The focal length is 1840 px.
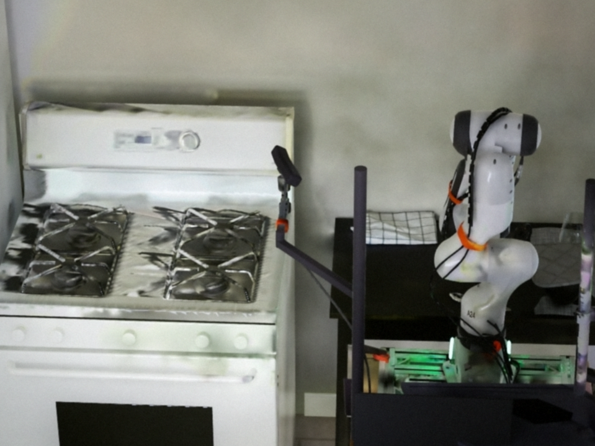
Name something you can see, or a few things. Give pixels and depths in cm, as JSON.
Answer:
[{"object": "grey woven placemat", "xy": [545, 309], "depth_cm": 504.2}, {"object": "white checked towel", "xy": [425, 224], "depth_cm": 539.2}]

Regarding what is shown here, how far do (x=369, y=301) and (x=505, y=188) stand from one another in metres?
0.782

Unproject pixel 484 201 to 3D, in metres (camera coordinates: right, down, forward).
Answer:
(0.452, -0.052, 4.437)

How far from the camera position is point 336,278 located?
14.424 feet

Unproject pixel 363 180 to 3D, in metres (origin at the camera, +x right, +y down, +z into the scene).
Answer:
(0.149, -0.096, 4.177)

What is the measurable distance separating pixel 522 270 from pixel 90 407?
1.216m

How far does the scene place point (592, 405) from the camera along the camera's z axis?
4.453 m

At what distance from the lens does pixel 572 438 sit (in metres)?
4.345

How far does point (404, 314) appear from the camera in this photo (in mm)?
5026

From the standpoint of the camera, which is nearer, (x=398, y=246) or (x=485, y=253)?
(x=485, y=253)

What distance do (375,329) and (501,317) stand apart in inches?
20.83

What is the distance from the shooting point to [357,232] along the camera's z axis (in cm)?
424.8

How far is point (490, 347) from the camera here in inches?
182.25

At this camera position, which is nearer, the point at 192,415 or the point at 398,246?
the point at 192,415

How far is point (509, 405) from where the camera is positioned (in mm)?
4304

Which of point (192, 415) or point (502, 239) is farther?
point (192, 415)

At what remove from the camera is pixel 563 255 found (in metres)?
5.051

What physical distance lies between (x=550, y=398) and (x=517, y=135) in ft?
2.118
